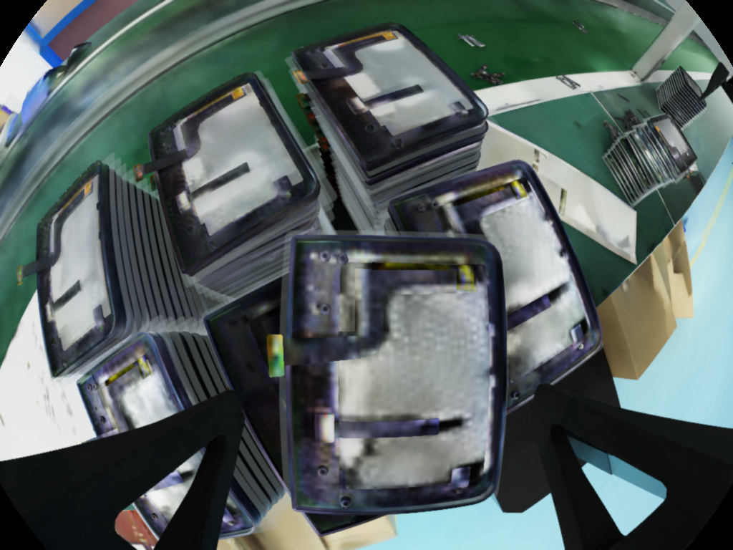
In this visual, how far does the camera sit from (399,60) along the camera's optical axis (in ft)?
0.533

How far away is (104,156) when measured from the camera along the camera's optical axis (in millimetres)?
369

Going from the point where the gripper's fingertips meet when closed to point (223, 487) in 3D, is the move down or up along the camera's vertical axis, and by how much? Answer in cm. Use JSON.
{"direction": "down", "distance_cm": 2.0}

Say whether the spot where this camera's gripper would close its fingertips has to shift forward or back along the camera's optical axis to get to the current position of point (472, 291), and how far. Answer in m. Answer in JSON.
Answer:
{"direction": "forward", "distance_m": 0.033}

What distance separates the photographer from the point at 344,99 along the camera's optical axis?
15.6cm

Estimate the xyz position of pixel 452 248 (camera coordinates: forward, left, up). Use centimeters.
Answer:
(12.2, -3.7, 1.2)

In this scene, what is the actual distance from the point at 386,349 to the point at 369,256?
0.127 feet

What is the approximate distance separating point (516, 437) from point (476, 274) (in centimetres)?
92.1

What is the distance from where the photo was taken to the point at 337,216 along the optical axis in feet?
1.076

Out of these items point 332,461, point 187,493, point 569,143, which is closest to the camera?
point 187,493

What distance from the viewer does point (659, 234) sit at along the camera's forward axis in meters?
0.322

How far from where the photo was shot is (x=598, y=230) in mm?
321

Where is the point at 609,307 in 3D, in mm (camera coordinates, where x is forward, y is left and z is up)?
(710, -792, -106)

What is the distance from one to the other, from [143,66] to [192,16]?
206 millimetres

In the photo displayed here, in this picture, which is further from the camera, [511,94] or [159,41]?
[159,41]

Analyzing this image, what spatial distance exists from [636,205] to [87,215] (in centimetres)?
67.1

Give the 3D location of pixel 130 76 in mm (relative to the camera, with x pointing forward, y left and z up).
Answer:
(406, 555, 465)

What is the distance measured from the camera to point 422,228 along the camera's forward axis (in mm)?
138

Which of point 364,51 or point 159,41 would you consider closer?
point 364,51

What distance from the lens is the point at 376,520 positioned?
63.8 centimetres

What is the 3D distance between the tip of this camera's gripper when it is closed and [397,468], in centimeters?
4.1

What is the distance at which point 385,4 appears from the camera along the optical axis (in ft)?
1.403

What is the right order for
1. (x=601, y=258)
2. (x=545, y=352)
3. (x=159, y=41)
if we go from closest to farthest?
(x=545, y=352) < (x=601, y=258) < (x=159, y=41)

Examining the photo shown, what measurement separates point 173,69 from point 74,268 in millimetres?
566

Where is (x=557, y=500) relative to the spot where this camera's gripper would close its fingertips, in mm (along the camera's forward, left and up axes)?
(-27, -51, -26)

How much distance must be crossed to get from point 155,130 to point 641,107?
895 millimetres
